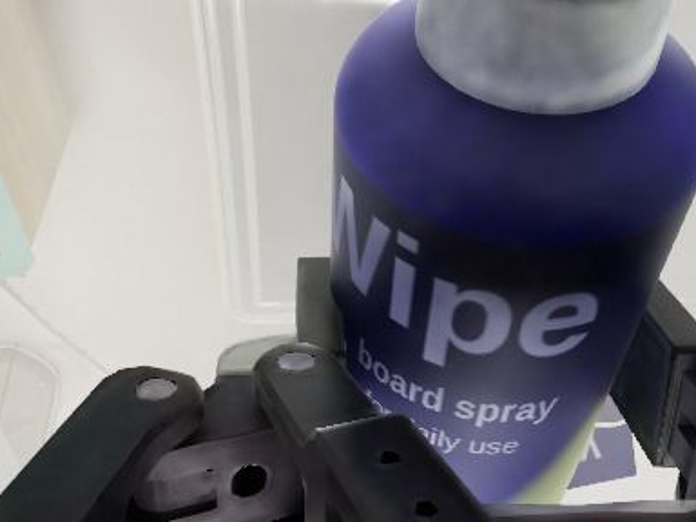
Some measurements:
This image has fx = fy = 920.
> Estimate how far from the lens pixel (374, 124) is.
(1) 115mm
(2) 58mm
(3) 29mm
1
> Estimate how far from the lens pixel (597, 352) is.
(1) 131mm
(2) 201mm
1
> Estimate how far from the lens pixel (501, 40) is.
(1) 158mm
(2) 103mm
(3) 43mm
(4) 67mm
2
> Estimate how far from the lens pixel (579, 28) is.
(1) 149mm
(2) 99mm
2
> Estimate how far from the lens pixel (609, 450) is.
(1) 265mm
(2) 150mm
1
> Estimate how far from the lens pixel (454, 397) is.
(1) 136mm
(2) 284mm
1
